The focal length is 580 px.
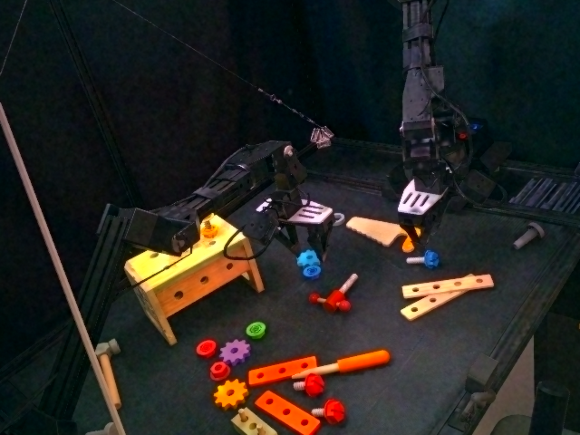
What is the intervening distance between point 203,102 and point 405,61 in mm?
526

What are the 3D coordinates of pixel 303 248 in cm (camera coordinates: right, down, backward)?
(2.7, 6.5, -120.9)

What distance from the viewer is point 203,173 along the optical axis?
1348mm

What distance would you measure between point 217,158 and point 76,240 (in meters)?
0.390

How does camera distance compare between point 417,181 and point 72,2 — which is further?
point 72,2

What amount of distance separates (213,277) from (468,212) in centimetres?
53.8

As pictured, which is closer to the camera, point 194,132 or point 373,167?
point 194,132

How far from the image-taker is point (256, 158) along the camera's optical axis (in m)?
0.918

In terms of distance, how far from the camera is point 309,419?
825 mm

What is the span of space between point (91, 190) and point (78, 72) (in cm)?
22.8

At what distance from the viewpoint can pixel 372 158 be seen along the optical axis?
1.496 meters

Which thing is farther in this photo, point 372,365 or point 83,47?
point 83,47

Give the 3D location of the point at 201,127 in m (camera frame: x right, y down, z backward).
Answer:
(-0.201, -0.206, -1.318)

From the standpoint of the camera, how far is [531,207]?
1.119 meters

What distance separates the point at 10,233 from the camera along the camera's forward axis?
1036 mm

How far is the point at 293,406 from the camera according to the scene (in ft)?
2.792

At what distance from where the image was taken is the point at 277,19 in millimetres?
1435

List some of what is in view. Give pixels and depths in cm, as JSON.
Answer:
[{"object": "yellow gear", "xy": [228, 402], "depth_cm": 88.1}, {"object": "orange strip", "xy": [276, 407], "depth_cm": 85.7}, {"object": "purple gear", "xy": [236, 358], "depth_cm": 96.0}, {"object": "blue headed toy bolt", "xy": [430, 261], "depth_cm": 104.3}]
